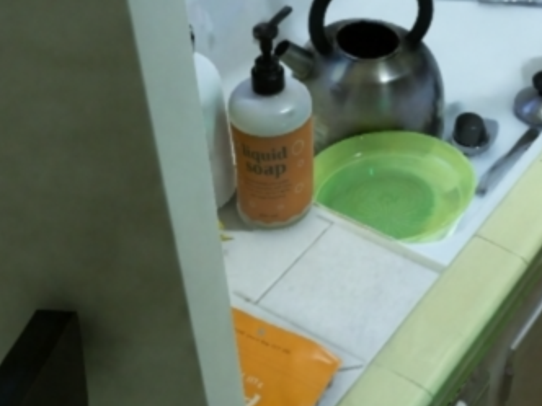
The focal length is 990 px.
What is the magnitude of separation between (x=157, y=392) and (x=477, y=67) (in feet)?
3.77

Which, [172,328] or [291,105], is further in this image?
[291,105]

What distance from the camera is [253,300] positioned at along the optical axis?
798 mm

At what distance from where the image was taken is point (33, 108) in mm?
145

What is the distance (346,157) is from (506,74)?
308 mm

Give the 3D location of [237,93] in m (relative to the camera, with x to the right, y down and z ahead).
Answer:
(-0.026, -0.086, 0.791)

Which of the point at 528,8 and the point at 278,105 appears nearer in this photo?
the point at 278,105

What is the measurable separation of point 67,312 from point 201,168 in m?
0.03

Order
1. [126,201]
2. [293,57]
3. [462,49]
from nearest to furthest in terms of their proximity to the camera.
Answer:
1. [126,201]
2. [293,57]
3. [462,49]

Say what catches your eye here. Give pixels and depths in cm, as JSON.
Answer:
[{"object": "silver kettle", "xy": [384, 67], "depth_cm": 108.4}, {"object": "soap bottle", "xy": [262, 172], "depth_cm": 80.6}]

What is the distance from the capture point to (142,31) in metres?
0.14

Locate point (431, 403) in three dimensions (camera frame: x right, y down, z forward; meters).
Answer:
(0.118, 0.147, 0.719)

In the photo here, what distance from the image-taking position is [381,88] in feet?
3.53

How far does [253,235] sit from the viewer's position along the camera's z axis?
0.85 m

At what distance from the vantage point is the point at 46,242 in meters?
0.17

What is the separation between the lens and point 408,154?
109.3 centimetres

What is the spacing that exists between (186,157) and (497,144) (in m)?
1.05

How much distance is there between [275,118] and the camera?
77.3 centimetres
